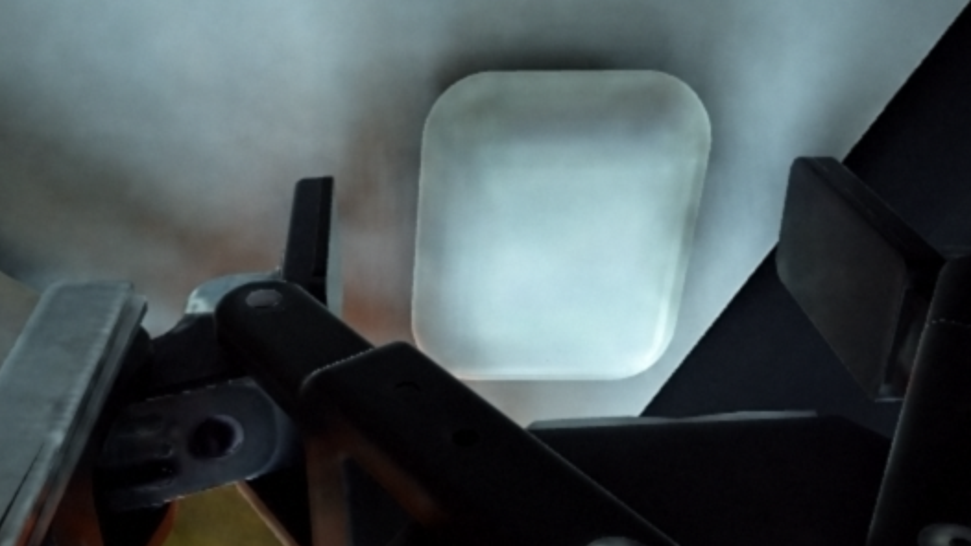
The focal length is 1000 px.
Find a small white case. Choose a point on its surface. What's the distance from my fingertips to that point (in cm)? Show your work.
Where the fingertips would meet: at (552, 199), depth ≈ 17.1 cm
Small white case: at (604, 203), depth ≈ 15.0 cm
Ahead = object depth − fingertip depth = 15.0 − 17.1 = -2.1 cm
Right of the fingertips ≈ 0.4 cm
Down from the fingertips ≈ 0.1 cm
Total distance = √(ahead² + right² + down²) = √((-2.1)² + 0.4² + 0.1²) = 2.1 cm
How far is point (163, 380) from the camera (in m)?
0.114
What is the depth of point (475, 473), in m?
0.082
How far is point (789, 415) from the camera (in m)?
0.100
